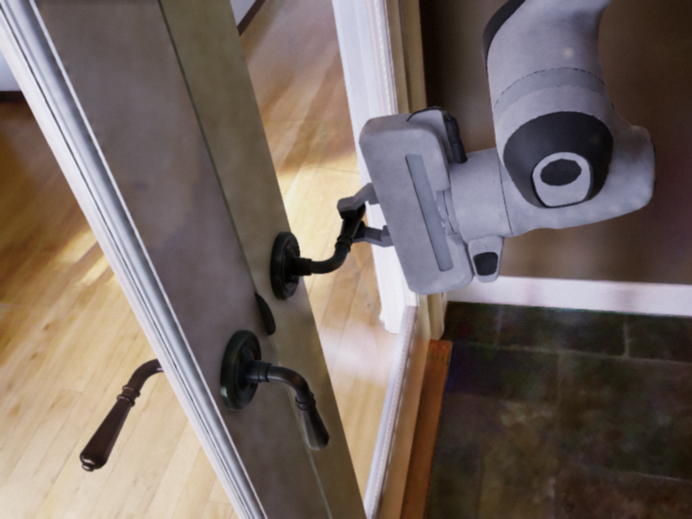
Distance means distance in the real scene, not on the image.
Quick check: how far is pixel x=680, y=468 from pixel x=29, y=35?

Approx. 4.9 feet

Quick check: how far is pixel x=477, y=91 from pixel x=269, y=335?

Approx. 3.2 feet

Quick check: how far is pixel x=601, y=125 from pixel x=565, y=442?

Approx. 3.8 feet

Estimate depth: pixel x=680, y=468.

Approx. 4.8 feet

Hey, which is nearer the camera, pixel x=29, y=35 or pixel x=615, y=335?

Pixel x=29, y=35

